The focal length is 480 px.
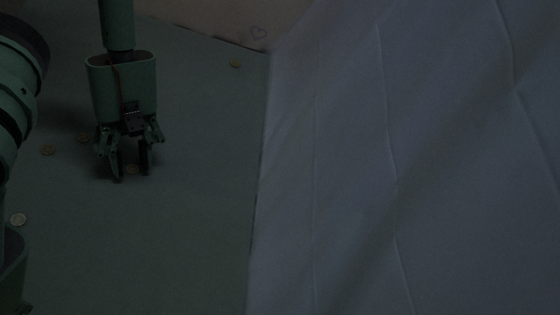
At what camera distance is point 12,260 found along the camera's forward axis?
1.208 ft

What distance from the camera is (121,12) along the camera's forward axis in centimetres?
64.8

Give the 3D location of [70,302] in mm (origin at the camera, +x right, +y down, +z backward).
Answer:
(-297, 205, -688)

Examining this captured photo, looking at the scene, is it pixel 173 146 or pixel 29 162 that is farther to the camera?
pixel 173 146

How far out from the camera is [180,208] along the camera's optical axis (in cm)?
82.4

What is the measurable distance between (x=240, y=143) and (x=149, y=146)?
7.78 inches

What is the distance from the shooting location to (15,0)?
2027 mm

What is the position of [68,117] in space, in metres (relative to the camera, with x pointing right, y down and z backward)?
(-0.380, -0.071, -0.870)

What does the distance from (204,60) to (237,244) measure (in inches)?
17.29

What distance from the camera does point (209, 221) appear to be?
82.4 cm

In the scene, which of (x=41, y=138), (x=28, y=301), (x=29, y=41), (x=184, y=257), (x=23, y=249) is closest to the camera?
(x=29, y=41)

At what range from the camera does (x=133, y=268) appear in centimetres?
74.1

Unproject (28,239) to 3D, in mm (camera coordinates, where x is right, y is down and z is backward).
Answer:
(-199, 65, -383)

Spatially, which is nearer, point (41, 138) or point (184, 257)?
point (184, 257)

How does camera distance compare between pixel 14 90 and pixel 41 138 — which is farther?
pixel 41 138

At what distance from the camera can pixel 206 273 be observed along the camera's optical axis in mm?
768

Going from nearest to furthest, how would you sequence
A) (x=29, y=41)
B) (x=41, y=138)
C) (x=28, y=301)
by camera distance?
(x=29, y=41) → (x=28, y=301) → (x=41, y=138)

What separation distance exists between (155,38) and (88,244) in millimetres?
500

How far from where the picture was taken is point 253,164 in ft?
3.023

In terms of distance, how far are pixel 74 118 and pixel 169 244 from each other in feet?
0.982

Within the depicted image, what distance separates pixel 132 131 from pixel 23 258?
0.366 metres

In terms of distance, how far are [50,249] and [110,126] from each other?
20.4cm

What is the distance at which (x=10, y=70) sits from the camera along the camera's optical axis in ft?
0.919
